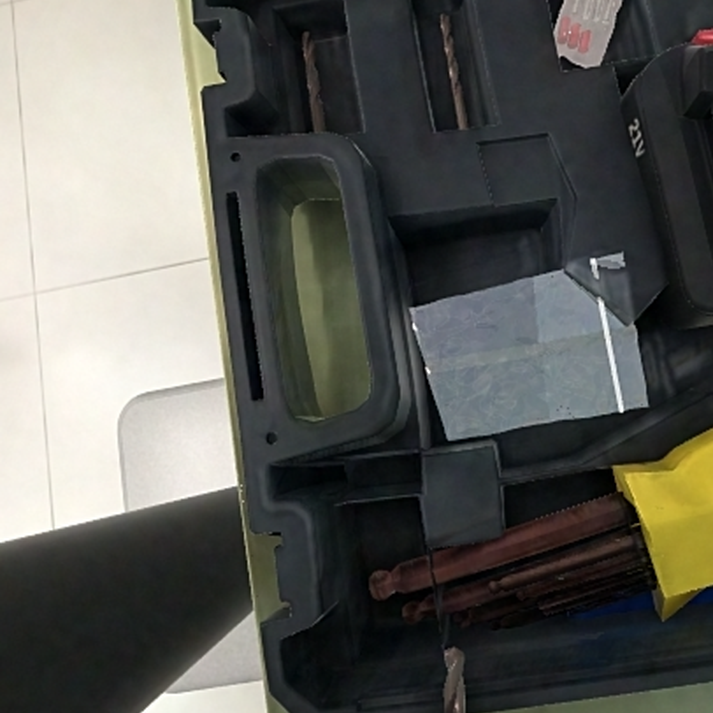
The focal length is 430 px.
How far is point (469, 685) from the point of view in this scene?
0.403ft

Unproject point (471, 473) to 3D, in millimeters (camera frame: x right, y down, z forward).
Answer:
(45, 44, 148)

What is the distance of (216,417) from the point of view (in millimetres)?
737

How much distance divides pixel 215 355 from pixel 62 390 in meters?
0.368

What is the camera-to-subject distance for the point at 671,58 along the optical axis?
14.8 centimetres

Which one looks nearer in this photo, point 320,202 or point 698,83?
point 698,83

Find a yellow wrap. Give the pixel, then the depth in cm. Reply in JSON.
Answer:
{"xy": [680, 508], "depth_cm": 11.6}

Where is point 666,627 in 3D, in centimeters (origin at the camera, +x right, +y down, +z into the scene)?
(10.6, 9.2, 12.3)

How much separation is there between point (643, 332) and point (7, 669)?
28.9 cm

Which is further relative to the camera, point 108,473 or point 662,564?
point 108,473

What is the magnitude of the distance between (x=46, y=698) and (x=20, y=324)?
46.65 inches

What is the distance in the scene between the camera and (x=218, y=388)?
0.746 meters

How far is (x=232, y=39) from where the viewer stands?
181 mm

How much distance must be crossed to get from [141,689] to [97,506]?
91.8 cm

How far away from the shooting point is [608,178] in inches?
6.20

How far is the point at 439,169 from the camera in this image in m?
0.170

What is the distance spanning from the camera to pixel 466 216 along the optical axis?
170 mm
